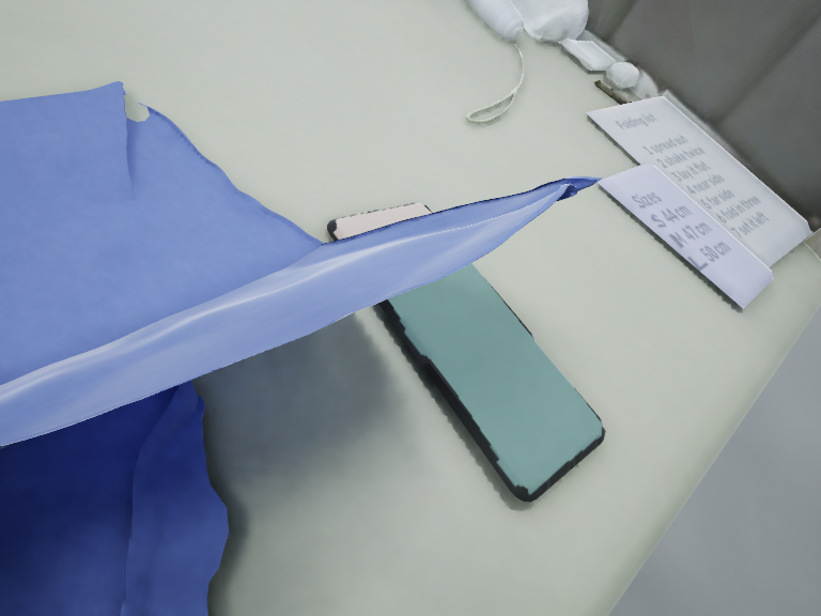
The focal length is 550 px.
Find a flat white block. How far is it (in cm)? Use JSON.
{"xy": [602, 61], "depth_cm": 61.5}
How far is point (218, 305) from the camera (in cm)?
22.0
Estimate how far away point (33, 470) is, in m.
0.17
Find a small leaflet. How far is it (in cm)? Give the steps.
Pixel: (733, 275)
Endpoints: (623, 171), (760, 291)
Size in pixels = √((760 - 623)² + (291 - 171)²) = 182 px
Real size ≈ 14.3 cm
Distance from the camera = focal length · real size / size in pixels = 550 · 14.3 / 182 = 43.2 cm
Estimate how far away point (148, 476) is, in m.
0.18
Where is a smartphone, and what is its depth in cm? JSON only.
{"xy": [526, 398], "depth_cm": 26.8}
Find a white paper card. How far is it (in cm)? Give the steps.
Pixel: (679, 148)
Endpoints: (623, 104), (790, 250)
Size in pixels = √((790 - 623)² + (250 - 104)²) = 222 px
Real size ≈ 20.5 cm
Distance from the camera = focal length · real size / size in pixels = 550 · 20.5 / 222 = 50.8 cm
